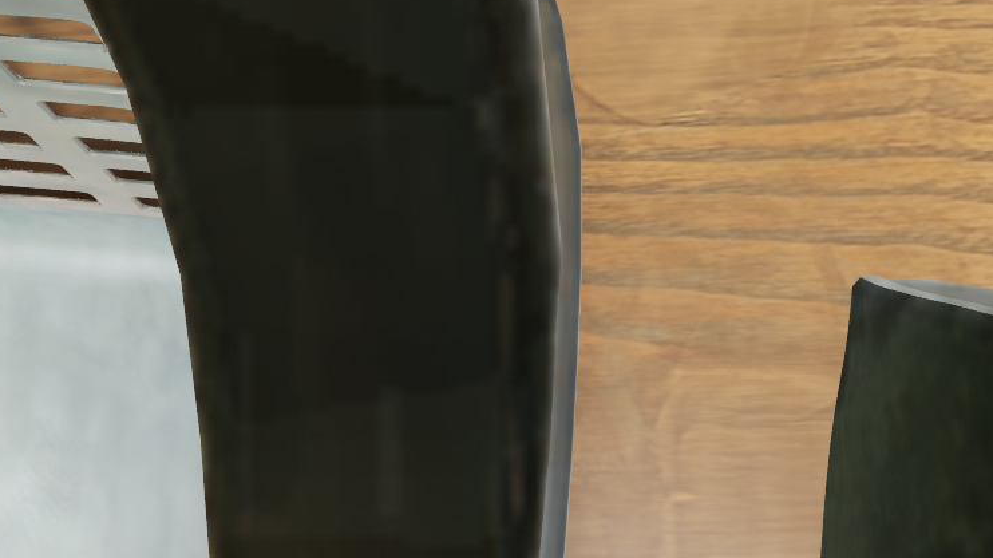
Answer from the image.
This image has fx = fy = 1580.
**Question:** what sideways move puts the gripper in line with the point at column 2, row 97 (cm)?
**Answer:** My estimate is 5.9 cm to the left.

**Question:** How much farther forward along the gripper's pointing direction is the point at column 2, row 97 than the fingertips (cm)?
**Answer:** Around 21.4 cm forward.

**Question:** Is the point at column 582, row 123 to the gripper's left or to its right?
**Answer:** Right!

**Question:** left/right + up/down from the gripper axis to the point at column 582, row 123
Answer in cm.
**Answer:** The gripper should go 6.5 cm to the right and 9.4 cm down.

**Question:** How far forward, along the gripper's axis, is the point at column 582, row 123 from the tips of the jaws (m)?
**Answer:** Still 0.323 m.

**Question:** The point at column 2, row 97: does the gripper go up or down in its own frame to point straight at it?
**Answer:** In the gripper's own frame, the vertical direction toward the point at column 2, row 97 is down.

